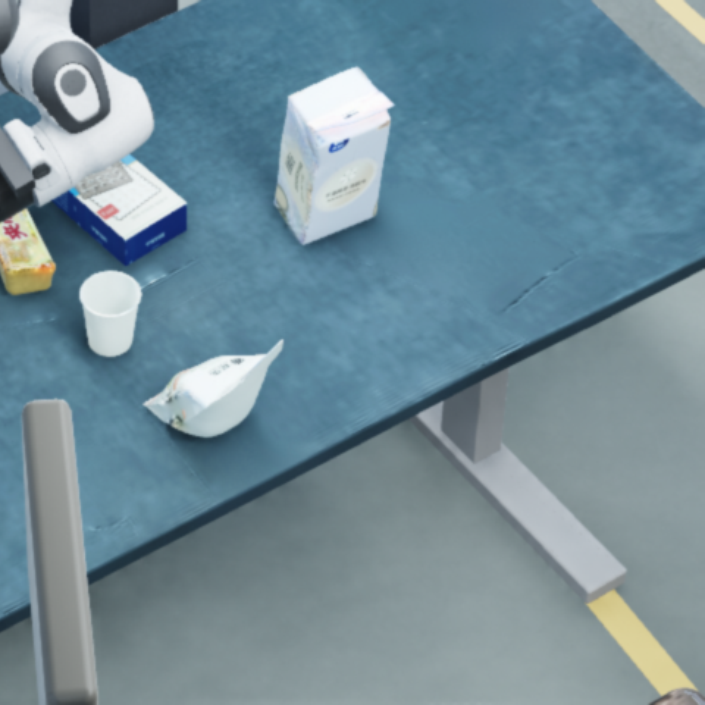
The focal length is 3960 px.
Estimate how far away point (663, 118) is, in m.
5.067
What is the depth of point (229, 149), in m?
5.034
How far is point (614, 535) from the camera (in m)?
5.571
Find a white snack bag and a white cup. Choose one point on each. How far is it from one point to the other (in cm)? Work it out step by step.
White snack bag: pixel (219, 404), depth ≈ 462.3 cm
White cup: pixel (99, 294), depth ≈ 480.5 cm
Offset across the image ≈ 19.4 cm
Depth offset = 480.5 − 462.3 = 18.2 cm
Total distance = √(offset across the image² + depth offset²) = √(19.4² + 18.2²) = 26.6 cm
